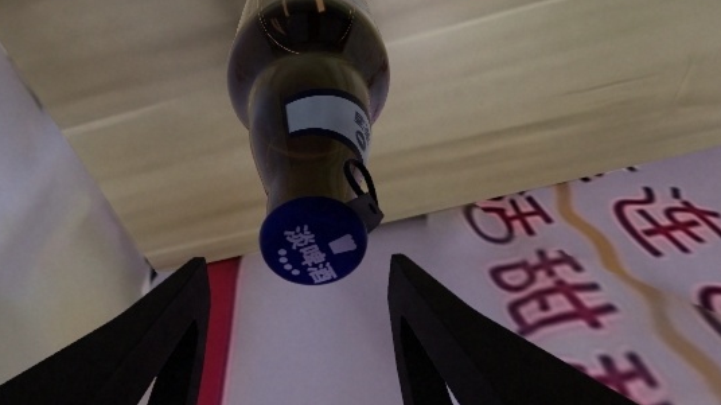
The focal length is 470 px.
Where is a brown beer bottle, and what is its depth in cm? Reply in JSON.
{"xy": [314, 27], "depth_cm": 17.5}
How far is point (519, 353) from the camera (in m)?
0.065
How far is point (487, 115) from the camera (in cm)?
34.6
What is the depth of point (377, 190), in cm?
38.5
